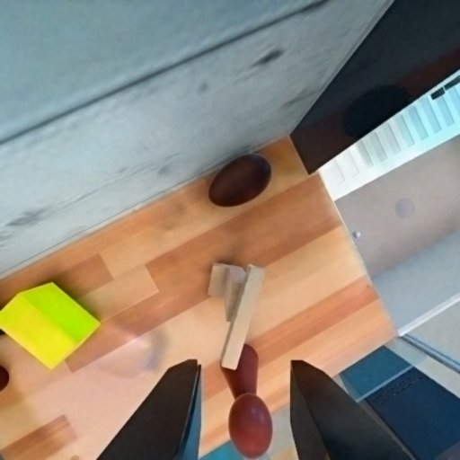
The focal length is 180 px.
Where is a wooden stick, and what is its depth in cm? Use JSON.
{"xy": [239, 331], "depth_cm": 11.1}
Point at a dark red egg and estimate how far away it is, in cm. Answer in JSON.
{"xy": [231, 182], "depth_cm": 13.9}
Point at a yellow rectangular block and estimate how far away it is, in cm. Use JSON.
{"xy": [52, 320], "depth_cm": 13.8}
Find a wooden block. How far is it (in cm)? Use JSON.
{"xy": [220, 277], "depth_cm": 16.2}
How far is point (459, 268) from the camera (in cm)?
23.0
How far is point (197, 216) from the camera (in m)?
0.175
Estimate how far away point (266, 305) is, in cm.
18.1
